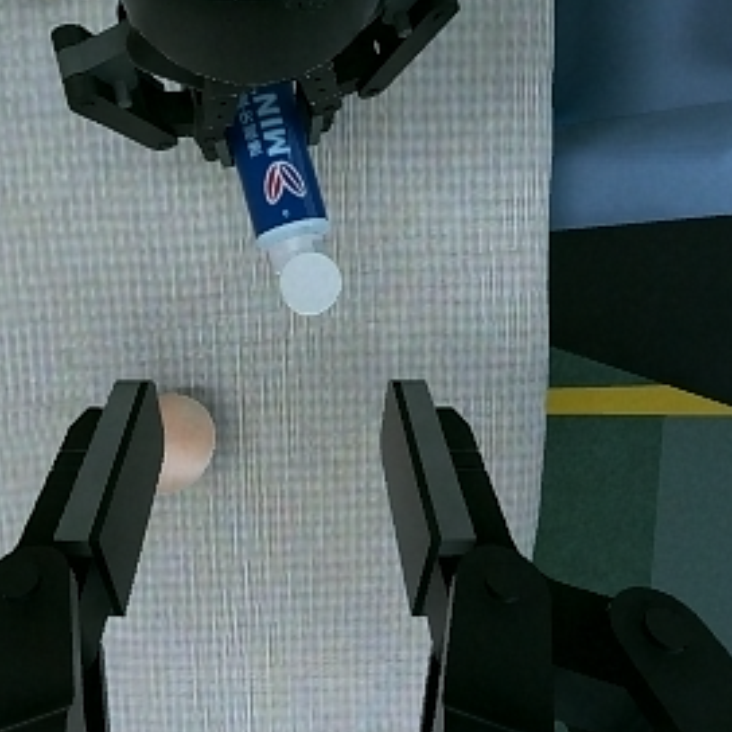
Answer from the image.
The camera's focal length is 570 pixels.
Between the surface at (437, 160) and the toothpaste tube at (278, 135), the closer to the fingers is the toothpaste tube.
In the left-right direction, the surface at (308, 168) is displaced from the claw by 1.2 centimetres to the right.
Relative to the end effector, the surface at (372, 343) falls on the right.
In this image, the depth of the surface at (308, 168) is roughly 25.6 centimetres.
